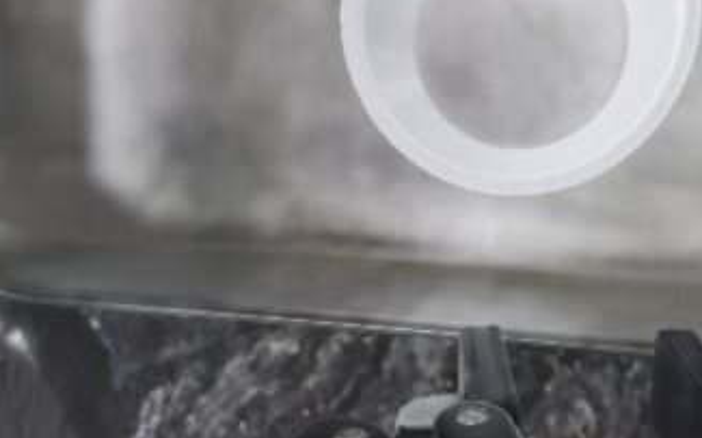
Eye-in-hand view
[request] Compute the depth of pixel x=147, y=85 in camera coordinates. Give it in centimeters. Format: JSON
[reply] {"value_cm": 37.2}
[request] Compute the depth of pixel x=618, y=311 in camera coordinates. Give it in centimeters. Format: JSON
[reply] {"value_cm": 24.8}
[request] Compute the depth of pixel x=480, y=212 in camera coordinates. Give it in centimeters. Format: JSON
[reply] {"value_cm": 34.5}
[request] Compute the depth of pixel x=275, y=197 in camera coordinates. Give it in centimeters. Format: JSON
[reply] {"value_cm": 36.4}
